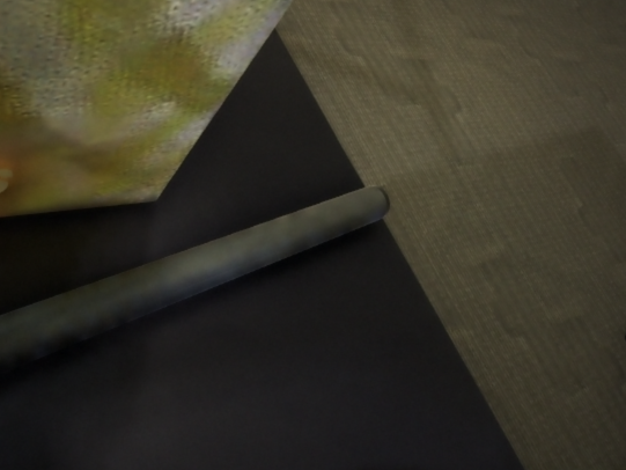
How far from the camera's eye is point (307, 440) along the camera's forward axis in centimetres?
13.8

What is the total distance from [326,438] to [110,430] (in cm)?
4.2

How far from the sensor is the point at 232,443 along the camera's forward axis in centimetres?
13.0

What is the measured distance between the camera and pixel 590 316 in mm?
1479

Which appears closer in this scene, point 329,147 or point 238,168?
point 238,168

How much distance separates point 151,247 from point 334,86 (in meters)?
1.333

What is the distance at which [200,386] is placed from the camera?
13.3cm

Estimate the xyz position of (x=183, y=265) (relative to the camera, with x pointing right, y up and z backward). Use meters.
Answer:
(-0.024, -0.006, -0.134)

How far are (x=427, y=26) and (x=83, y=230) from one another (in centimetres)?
172.6

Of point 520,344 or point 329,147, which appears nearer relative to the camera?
point 329,147

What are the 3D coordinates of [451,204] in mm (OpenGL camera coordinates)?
(275, 61, -1435)

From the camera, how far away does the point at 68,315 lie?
0.385 feet

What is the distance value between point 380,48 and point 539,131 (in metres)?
0.470

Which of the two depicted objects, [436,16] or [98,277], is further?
[436,16]

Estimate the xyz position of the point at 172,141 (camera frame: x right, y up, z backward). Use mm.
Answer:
(-25, 17, -130)

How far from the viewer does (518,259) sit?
1454 millimetres

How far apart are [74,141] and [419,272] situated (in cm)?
119.0

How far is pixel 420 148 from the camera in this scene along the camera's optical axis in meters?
1.479

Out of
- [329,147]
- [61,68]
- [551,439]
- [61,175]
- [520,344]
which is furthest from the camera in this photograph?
[520,344]

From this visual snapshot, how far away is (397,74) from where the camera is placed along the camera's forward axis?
1.577 m

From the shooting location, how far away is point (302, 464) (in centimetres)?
13.5

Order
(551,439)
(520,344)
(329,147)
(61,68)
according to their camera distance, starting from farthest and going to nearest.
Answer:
(520,344) → (551,439) → (329,147) → (61,68)

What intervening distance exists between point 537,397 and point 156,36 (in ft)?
4.198
